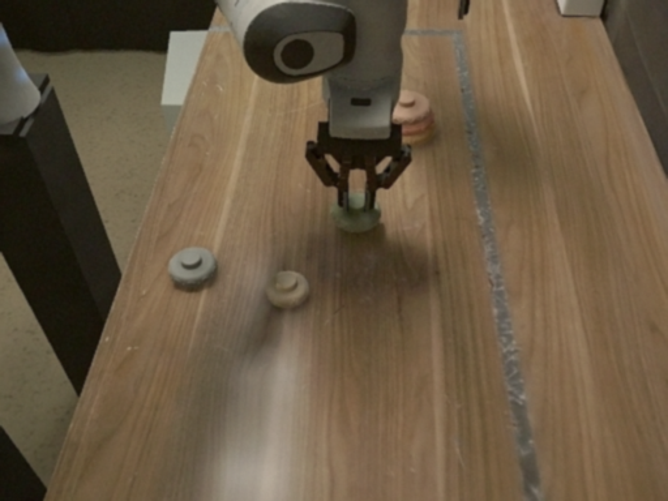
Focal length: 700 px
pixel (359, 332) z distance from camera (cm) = 82
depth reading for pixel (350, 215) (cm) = 91
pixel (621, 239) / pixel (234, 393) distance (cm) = 54
